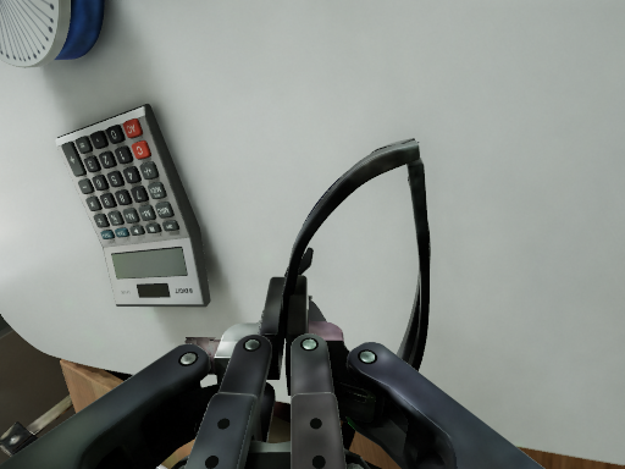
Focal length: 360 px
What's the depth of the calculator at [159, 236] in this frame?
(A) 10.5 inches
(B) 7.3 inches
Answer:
A
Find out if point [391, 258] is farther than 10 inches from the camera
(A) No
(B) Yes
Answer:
A
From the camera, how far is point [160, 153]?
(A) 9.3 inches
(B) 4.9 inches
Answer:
A
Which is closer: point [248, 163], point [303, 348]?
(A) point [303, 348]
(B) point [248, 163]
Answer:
A
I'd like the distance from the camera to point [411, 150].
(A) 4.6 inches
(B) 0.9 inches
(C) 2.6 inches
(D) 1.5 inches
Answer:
A
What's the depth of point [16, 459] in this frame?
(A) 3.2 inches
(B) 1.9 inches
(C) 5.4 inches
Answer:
A
